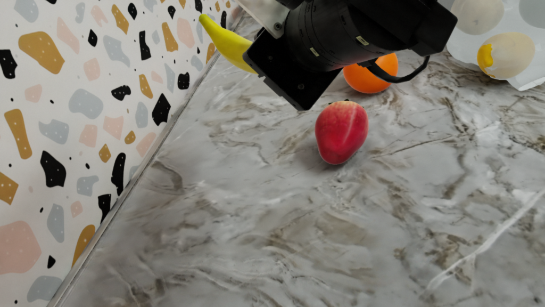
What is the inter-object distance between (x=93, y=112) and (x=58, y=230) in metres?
0.15

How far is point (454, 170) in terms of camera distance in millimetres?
472

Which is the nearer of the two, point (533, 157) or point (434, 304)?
point (434, 304)

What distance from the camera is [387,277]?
38.9cm

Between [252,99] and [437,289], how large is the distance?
0.41 metres

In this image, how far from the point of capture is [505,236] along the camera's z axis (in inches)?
15.50

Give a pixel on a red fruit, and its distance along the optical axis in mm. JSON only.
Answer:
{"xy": [342, 140], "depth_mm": 502}

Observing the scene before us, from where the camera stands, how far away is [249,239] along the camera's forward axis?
462 millimetres

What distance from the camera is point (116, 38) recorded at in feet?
2.10

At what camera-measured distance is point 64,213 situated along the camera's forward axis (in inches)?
20.36

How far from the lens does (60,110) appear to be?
1.725 ft

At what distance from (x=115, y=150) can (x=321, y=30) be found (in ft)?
1.34

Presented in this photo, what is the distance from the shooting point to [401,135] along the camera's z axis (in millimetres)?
539

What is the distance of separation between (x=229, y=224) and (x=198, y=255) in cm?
4.6

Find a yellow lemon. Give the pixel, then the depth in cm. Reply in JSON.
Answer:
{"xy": [482, 64], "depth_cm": 56.3}

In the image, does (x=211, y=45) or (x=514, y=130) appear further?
(x=211, y=45)

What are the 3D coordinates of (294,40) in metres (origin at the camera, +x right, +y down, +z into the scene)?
(0.015, -0.078, 0.330)

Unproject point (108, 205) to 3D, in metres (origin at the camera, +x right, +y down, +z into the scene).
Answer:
(-0.204, 0.065, 0.592)

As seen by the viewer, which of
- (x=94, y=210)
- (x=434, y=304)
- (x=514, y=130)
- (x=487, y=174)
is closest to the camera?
(x=434, y=304)
